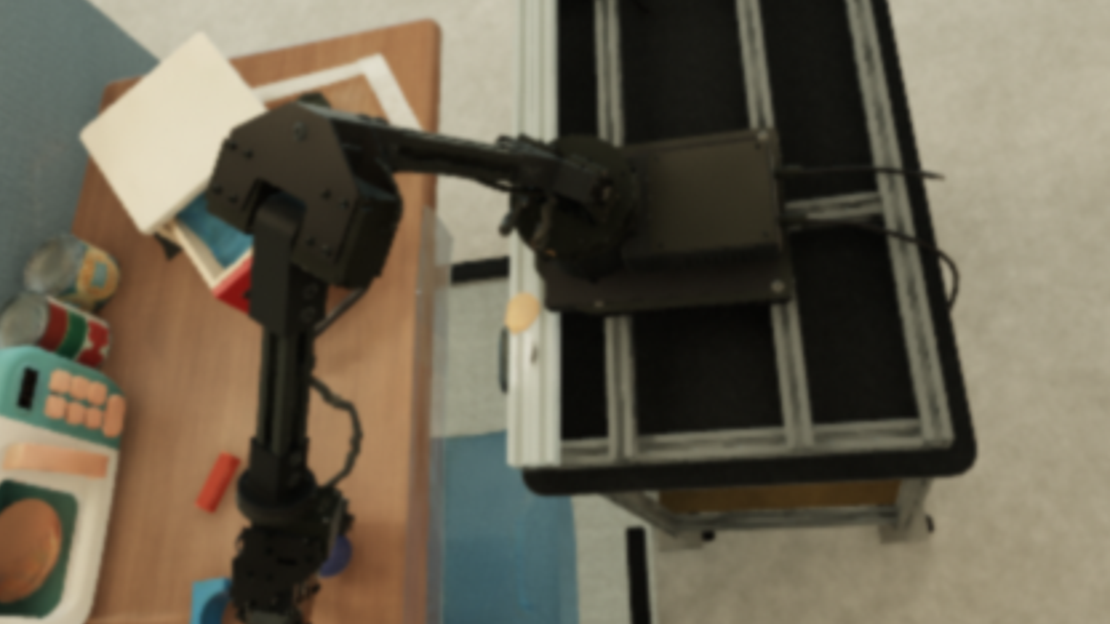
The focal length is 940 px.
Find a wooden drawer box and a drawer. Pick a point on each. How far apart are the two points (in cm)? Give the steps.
Wooden drawer box: pixel (174, 142), depth ~ 84.9 cm
Drawer: pixel (238, 294), depth ~ 80.3 cm
Difference across the image ~ 15.1 cm
Depth difference = 84.9 - 80.3 = 4.6 cm
Total distance = sqrt(difference across the image**2 + depth difference**2) = sqrt(15.1**2 + 4.6**2) = 15.8 cm
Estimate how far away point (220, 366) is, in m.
0.856
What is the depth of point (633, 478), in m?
0.744
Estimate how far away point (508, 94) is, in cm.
172.4
